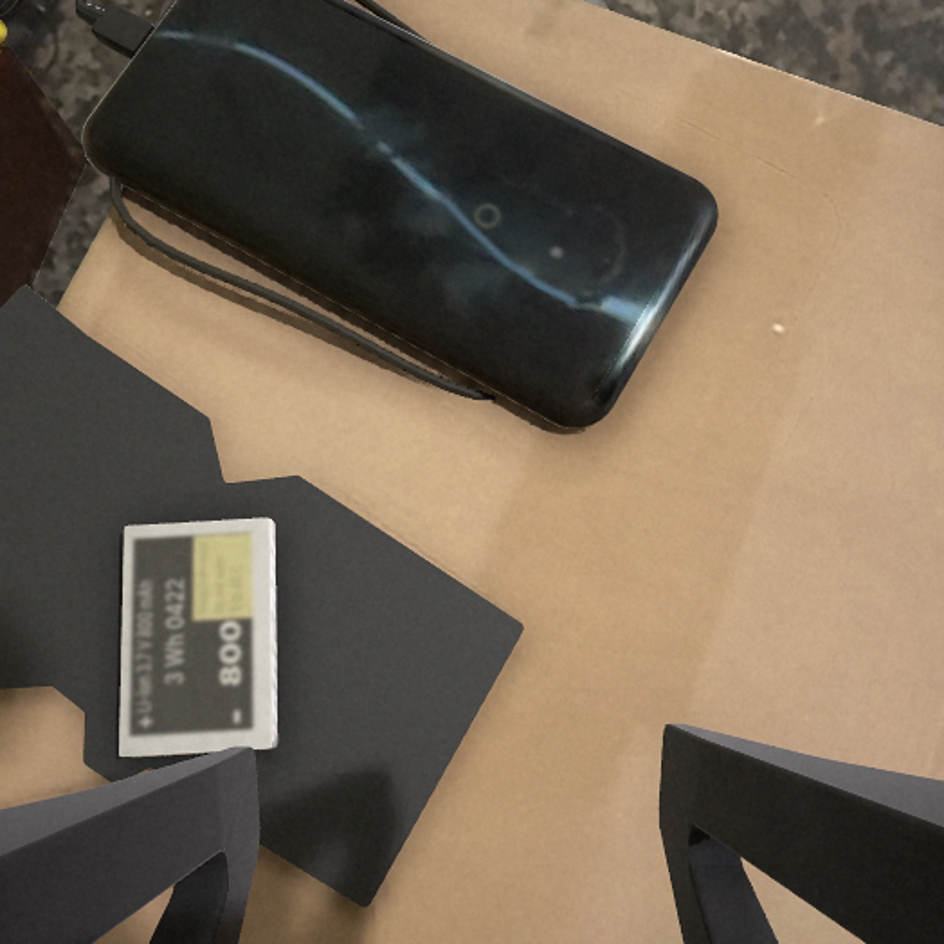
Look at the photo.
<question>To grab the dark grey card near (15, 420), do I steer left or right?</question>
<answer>left</answer>
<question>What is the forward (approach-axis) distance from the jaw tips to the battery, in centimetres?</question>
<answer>8.1</answer>
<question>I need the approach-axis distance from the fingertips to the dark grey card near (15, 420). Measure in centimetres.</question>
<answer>10.6</answer>
